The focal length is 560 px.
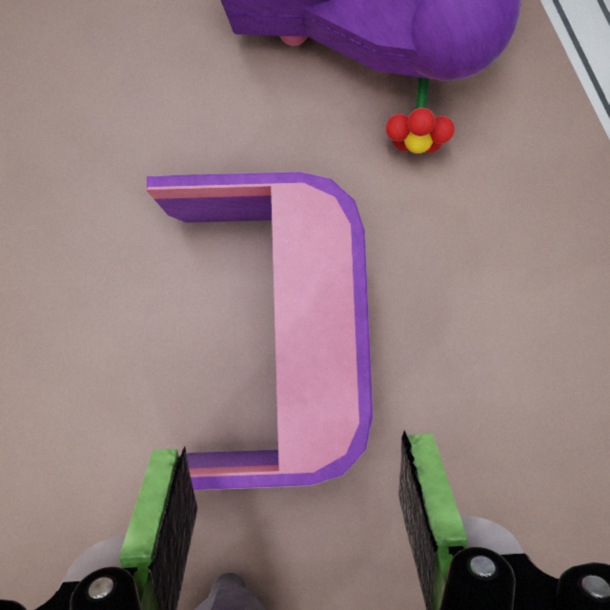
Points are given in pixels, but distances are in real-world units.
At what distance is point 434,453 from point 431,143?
139 mm

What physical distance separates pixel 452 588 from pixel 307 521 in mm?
136

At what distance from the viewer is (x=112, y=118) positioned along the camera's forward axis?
24.6 centimetres

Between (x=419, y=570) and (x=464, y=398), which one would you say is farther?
(x=464, y=398)

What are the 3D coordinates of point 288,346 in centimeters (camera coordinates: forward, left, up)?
(18.9, 0.6, -1.4)

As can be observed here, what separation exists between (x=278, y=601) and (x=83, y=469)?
3.80 inches

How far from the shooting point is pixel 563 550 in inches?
9.02

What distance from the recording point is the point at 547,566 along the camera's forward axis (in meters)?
0.228

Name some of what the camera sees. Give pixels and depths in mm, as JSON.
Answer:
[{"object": "purple toy block", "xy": [333, 251], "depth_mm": 193}]

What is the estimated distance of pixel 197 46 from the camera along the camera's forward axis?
0.250 metres

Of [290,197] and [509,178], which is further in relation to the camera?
[509,178]

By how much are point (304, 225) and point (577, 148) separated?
0.455 feet

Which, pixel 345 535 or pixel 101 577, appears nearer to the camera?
pixel 101 577

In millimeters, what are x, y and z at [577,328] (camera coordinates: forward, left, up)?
(239, -117, -10)

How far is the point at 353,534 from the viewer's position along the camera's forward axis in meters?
0.229

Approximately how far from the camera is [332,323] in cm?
19.0

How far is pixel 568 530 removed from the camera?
230 mm

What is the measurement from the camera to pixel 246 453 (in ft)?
0.736
